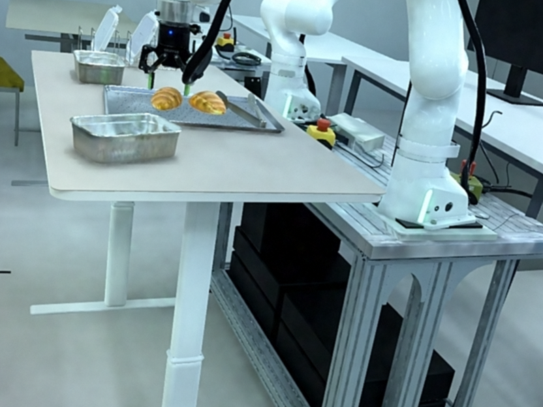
distance from camera to the silver metal container at (85, 68)? Answer: 1.69 meters
How far is the silver metal container at (85, 68) to the clear plastic lid at (109, 21)? Answer: 0.34 meters
Identify whichever of the clear plastic lid at (109, 21) and the spot at pixel (177, 11) lies farther from the camera. Answer: the clear plastic lid at (109, 21)
what is distance of the spot at pixel (144, 265) to the camera Answer: 2.59 meters
